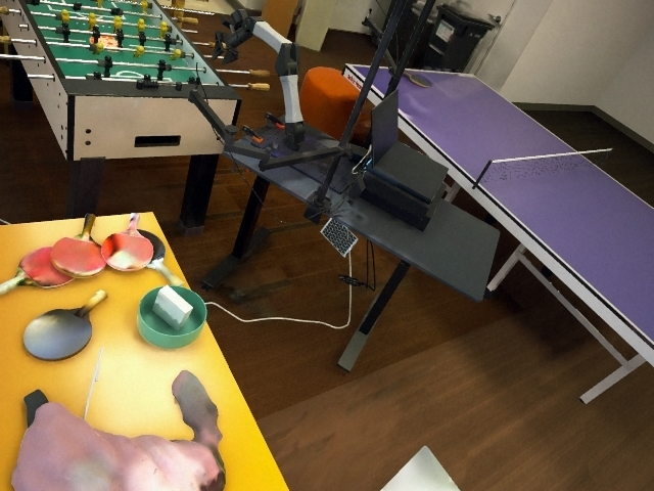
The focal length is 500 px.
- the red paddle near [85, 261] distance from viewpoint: 1.4 meters
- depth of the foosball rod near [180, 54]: 2.5 meters
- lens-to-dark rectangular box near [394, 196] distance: 2.0 meters
